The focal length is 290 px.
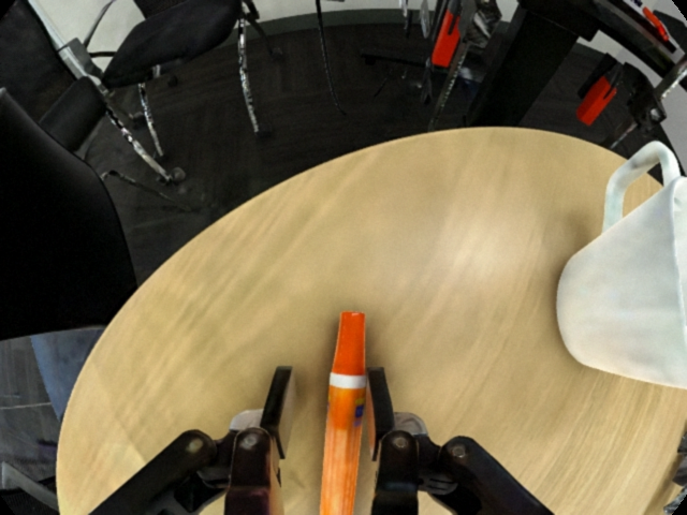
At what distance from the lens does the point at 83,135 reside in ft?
1.604

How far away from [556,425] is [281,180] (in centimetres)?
97.2

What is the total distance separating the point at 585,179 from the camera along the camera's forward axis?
0.155 meters

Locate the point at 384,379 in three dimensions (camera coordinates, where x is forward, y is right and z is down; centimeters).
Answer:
(10.9, 1.7, 5.0)

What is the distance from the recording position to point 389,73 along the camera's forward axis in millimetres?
1096

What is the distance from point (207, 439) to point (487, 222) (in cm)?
16.4

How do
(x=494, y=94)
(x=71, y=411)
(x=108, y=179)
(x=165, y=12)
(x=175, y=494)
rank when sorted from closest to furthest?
(x=175, y=494) → (x=71, y=411) → (x=494, y=94) → (x=165, y=12) → (x=108, y=179)

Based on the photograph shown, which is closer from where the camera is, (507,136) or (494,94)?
(507,136)

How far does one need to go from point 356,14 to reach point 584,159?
5.174ft

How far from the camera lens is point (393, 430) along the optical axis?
0.082 metres

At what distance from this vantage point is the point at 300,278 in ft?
0.457

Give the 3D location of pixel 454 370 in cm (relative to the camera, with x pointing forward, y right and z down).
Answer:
(12.7, 5.5, 5.6)

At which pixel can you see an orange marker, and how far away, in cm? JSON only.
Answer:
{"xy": [344, 395], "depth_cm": 11.0}

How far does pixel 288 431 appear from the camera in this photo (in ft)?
0.326

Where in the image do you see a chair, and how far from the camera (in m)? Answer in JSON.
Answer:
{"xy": [174, 37], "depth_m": 0.551}

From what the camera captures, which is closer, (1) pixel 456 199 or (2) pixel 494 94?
(1) pixel 456 199

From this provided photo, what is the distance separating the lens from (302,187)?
152 mm

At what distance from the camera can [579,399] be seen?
0.387 feet

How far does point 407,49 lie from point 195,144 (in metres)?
1.094
